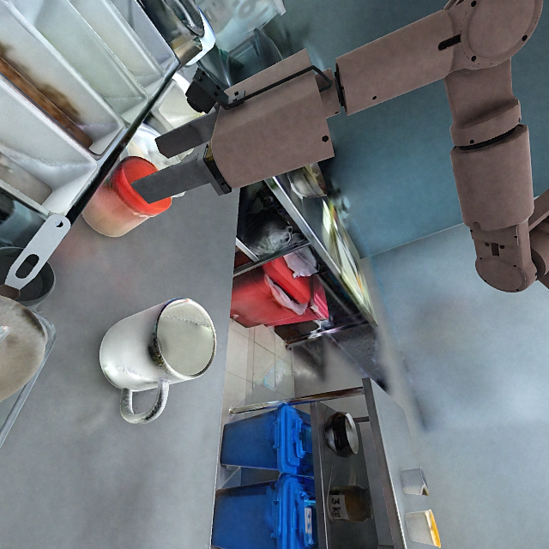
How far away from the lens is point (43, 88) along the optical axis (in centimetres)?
29.5

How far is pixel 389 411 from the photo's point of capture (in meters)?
1.384

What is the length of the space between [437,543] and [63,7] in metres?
1.608

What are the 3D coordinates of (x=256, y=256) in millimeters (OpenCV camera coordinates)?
(-101, -101, 1497)

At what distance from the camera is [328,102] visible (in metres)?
0.243

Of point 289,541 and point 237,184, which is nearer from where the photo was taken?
point 237,184

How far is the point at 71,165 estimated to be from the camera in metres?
0.270

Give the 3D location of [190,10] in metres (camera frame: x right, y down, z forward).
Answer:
(-0.177, -0.558, 0.579)

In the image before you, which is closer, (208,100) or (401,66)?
(401,66)

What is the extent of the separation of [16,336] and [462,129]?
381mm

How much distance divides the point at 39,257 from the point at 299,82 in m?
0.246

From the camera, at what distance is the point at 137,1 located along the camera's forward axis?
0.443 meters

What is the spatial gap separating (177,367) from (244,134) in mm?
270

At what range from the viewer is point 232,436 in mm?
1478

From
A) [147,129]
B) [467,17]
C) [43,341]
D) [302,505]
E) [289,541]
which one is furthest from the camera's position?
[302,505]

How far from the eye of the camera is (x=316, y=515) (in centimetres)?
113.7

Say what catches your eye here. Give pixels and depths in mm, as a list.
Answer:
- plastic bag (276, 232): 1388 mm
- blue bin (251, 447): 1374 mm
- condiment insert (66, 37): 331 mm
- light grey flat utensil (48, 235): 208 mm

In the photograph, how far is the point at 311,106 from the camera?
0.201 metres
